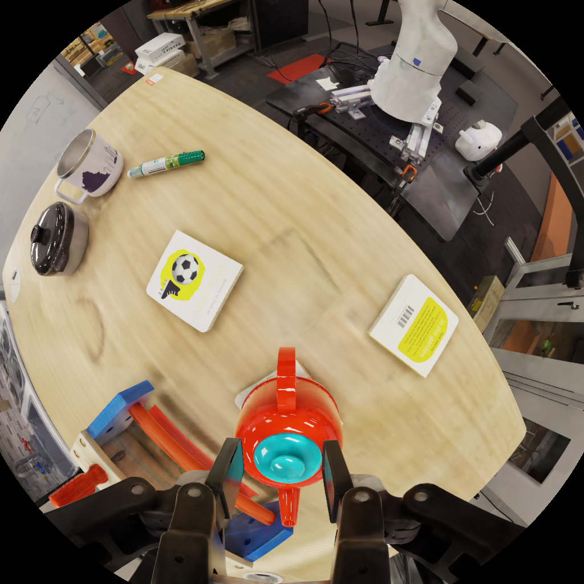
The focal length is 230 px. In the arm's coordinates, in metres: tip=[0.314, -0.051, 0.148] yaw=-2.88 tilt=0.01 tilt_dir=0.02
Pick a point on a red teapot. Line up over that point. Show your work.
Red teapot: at (270, 415)
Where the gripper would land: (286, 404)
Error right in the picture: about -0.013 m
Error up in the picture: about -0.014 m
Picture right, in the arm's axes = (cos(yaw), sin(yaw)) = (cos(-2.88), sin(-2.88)) = (-0.966, -0.259)
Picture up, in the arm's axes = (-sin(yaw), cos(yaw)) = (0.259, -0.966)
Move = error right * picture right + error up * picture up = -0.013 * (-0.966, -0.259) + (-0.014) * (0.259, -0.966) = (0.009, 0.017) m
Target = tip + move = (0.314, -0.051) + (0.009, 0.017) = (0.323, -0.034) m
Length of the move = sqrt(0.009^2 + 0.017^2) = 0.019 m
Lined up to begin with (within 0.02 m)? 0.019 < 0.02, so yes
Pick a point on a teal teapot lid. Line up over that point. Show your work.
Teal teapot lid: at (291, 466)
Where the gripper would land: (286, 404)
Error right in the picture: about 0.004 m
Error up in the picture: about -0.050 m
Picture right, in the arm's axes = (cos(yaw), sin(yaw)) = (cos(-2.88), sin(-2.88)) = (-0.966, -0.259)
Picture up, in the arm's axes = (-sin(yaw), cos(yaw)) = (0.259, -0.966)
Move = error right * picture right + error up * picture up = 0.004 * (-0.966, -0.259) + (-0.050) * (0.259, -0.966) = (-0.017, 0.047) m
Target = tip + move = (0.314, -0.051) + (-0.017, 0.047) = (0.297, -0.004) m
Length of the move = sqrt((-0.017)^2 + 0.047^2) = 0.050 m
Lined up to begin with (within 0.02 m)? 0.050 >= 0.02, so no
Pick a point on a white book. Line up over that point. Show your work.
White book: at (190, 274)
Where the gripper would land: (286, 404)
Error right in the picture: about -0.116 m
Error up in the picture: about 0.109 m
Picture right, in the arm's axes = (cos(yaw), sin(yaw)) = (cos(-2.88), sin(-2.88)) = (-0.966, -0.259)
Picture up, in the arm's axes = (-sin(yaw), cos(yaw)) = (0.259, -0.966)
Move = error right * picture right + error up * picture up = -0.116 * (-0.966, -0.259) + 0.109 * (0.259, -0.966) = (0.140, -0.075) m
Target = tip + move = (0.314, -0.051) + (0.140, -0.075) = (0.454, -0.126) m
Length of the move = sqrt(0.140^2 + (-0.075)^2) = 0.159 m
Lined up to begin with (within 0.02 m)? 0.159 >= 0.02, so no
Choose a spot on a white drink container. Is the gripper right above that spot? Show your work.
White drink container: at (87, 161)
Where the gripper would land: (286, 404)
Error right in the picture: about -0.287 m
Error up in the picture: about 0.270 m
Picture right, in the arm's axes = (cos(yaw), sin(yaw)) = (cos(-2.88), sin(-2.88)) = (-0.966, -0.259)
Picture up, in the arm's axes = (-sin(yaw), cos(yaw)) = (0.259, -0.966)
Move = error right * picture right + error up * picture up = -0.287 * (-0.966, -0.259) + 0.270 * (0.259, -0.966) = (0.347, -0.186) m
Target = tip + move = (0.314, -0.051) + (0.347, -0.186) = (0.661, -0.237) m
Length of the move = sqrt(0.347^2 + (-0.186)^2) = 0.394 m
Lined up (within 0.02 m)? 0.394 >= 0.02, so no
